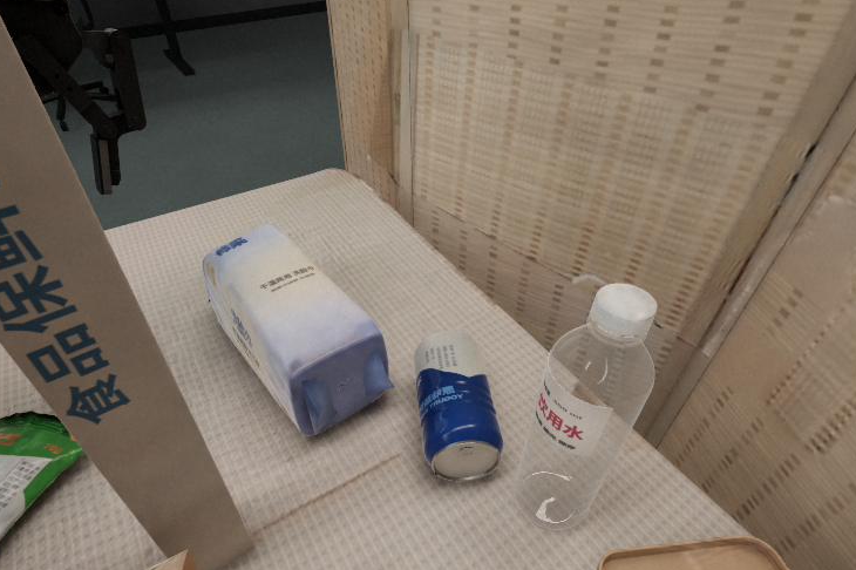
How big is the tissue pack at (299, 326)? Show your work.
Real span ≈ 21.4 cm
Edge pixels: (234, 239), (360, 409)
Span in the image = √((360 - 234)² + (409 - 239)²) = 212 px
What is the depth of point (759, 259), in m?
0.603
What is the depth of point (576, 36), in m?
0.586
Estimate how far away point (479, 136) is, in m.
0.734
